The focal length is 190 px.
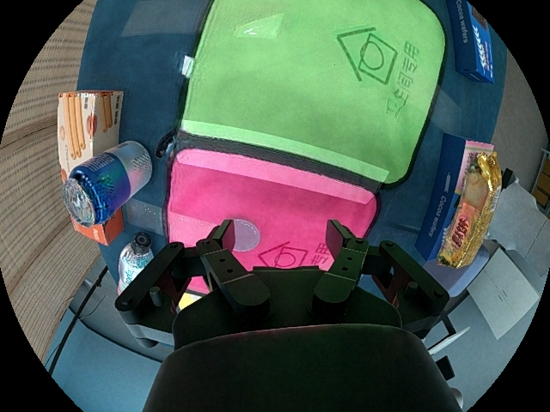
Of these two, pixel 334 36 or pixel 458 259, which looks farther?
pixel 458 259

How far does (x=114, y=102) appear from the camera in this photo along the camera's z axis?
0.152 metres

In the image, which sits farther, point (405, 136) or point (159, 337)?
point (405, 136)

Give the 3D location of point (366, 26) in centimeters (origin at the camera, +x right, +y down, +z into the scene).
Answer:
(10.1, -19.8, 13.0)

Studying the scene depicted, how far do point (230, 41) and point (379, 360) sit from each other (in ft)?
0.772

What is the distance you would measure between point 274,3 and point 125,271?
0.406m

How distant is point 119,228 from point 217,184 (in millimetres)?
197

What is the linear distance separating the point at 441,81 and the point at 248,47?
249 millimetres

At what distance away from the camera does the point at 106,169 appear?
132 millimetres

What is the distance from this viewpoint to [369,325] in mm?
26

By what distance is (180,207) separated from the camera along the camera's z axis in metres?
0.239

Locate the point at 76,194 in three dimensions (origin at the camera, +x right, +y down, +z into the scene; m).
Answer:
(-0.179, -0.010, 0.109)

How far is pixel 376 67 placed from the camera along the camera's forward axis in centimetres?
15.6

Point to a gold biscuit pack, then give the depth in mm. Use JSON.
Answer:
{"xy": [477, 209], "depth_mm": 157}

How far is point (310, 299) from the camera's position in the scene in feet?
0.209

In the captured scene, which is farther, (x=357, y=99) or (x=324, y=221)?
(x=324, y=221)

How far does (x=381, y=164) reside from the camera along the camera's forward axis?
21.5 centimetres

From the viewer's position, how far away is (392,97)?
17.2 centimetres
